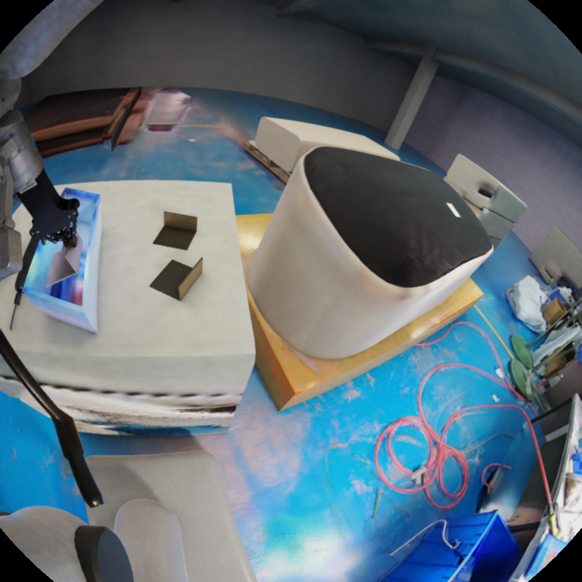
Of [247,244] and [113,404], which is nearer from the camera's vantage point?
[113,404]

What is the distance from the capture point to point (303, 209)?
0.762 metres

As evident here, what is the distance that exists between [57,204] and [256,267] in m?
0.885

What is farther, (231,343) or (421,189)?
(421,189)

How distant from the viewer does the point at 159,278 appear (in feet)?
1.407

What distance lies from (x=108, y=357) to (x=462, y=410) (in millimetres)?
1694

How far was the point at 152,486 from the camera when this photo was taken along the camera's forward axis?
1.743ft

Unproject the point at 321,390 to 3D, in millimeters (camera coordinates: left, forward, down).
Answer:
(-142, 1118, 453)

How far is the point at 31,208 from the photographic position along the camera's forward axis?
0.664 feet

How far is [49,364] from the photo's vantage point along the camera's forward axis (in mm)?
283

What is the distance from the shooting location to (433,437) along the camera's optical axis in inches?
44.18

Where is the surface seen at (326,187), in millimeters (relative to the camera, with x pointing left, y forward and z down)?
(-114, 780, -333)

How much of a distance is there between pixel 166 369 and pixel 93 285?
0.186m

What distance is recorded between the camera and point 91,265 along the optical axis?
33.5 cm

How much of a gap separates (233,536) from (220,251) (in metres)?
0.800

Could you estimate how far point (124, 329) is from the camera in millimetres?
346

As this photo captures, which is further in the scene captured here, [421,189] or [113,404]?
[421,189]
